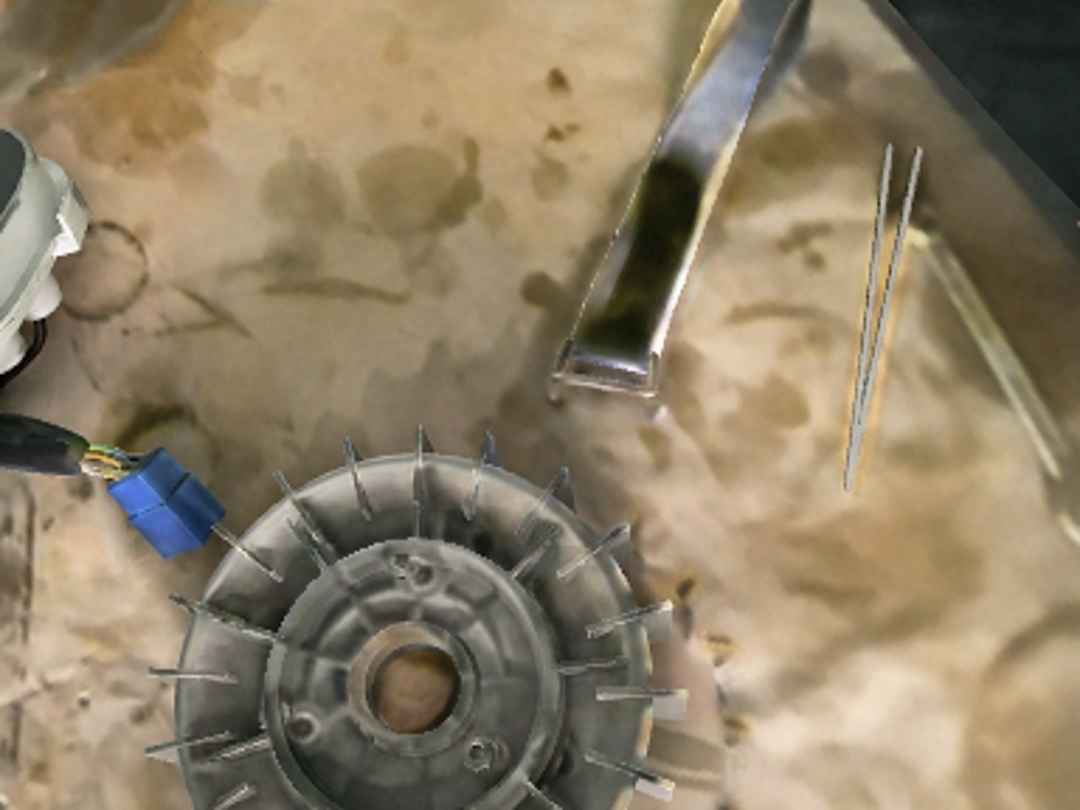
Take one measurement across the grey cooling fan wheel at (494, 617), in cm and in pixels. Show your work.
True size ≈ 13.2 cm
Edges: (191, 617), (671, 617)
Apparent size = 671 - 191 = 480 px
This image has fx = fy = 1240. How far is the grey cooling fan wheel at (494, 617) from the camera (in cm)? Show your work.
Distance from the camera = focal length × true size / apparent size = 1240 × 13.2 / 480 = 34.1 cm
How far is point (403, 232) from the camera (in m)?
0.426
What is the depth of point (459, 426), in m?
0.404
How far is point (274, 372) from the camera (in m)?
0.417
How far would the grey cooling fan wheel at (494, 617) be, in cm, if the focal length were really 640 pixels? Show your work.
Distance from the camera = focal length × true size / apparent size = 640 × 13.2 / 480 = 17.6 cm
